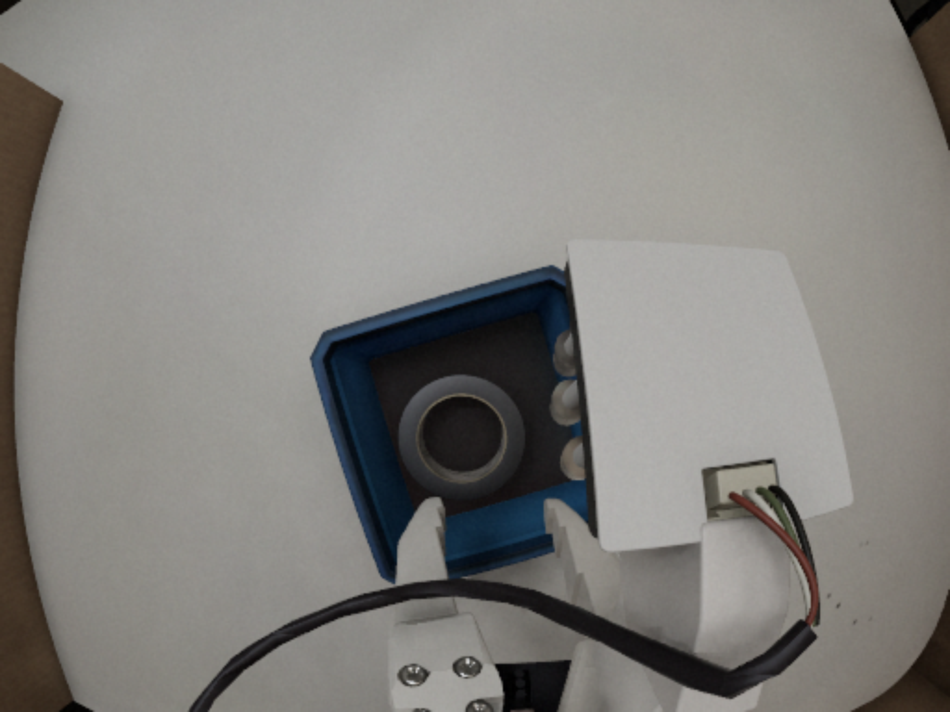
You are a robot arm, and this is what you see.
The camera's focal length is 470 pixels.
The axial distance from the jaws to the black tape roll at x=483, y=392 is 69 millimeters.
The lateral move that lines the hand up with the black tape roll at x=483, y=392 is 3 millimeters to the left.
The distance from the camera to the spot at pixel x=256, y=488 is 232 millimeters.
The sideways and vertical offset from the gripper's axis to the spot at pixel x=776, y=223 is 177 millimeters to the right and 86 millimeters up.
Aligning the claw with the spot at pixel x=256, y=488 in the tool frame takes 128 millimeters to the left and 55 millimeters down.
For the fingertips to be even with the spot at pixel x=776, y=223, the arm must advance 130 millimeters.
